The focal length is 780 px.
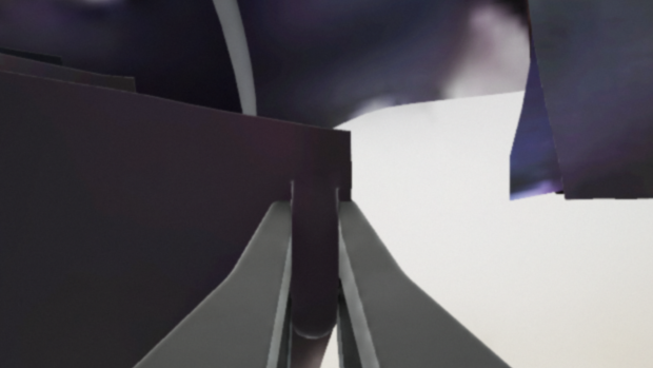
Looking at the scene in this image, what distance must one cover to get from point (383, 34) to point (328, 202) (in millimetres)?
46

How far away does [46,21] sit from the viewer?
12.7 cm

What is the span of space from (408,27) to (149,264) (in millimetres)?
72

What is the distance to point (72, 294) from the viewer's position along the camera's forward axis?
0.16 metres

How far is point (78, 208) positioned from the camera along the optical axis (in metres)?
0.14

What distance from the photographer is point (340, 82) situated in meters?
0.17

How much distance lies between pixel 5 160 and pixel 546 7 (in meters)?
0.11

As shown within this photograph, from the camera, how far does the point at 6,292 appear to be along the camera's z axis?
0.515ft

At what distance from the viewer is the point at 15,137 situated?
13.5cm

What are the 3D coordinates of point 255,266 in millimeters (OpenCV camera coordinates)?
(-10, 12, 114)

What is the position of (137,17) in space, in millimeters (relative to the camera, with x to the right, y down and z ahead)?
(-31, -27, 127)

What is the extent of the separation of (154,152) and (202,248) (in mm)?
23

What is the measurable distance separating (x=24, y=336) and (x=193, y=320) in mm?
83

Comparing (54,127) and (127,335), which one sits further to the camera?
(127,335)

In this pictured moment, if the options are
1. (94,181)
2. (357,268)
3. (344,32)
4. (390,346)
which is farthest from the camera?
(344,32)

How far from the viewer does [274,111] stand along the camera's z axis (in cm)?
17.4

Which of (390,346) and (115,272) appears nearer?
(390,346)

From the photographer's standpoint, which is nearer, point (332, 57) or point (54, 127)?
point (54, 127)

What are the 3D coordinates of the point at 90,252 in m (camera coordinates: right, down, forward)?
(-0.046, 0.013, 0.150)

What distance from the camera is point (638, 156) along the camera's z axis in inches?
6.49

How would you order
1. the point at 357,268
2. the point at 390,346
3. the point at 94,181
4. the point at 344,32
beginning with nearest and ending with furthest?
1. the point at 390,346
2. the point at 357,268
3. the point at 94,181
4. the point at 344,32

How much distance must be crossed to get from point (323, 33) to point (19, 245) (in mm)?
74

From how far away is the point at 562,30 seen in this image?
155mm
